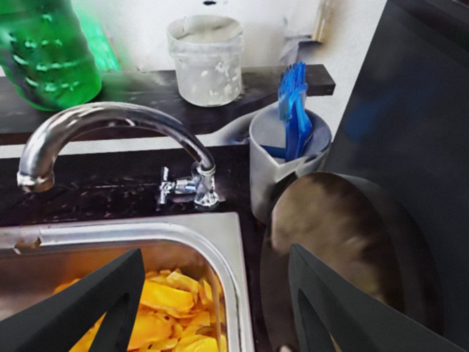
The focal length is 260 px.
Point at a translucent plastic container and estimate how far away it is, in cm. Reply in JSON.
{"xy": [215, 82], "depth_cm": 30.0}
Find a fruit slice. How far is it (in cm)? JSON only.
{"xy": [168, 302], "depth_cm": 41.2}
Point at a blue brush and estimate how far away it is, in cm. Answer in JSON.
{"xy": [289, 81], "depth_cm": 22.8}
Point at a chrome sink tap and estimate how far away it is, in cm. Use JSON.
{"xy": [201, 186], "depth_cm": 36.8}
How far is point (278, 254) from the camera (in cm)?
29.1
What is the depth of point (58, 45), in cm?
26.5
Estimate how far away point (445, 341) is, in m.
0.042
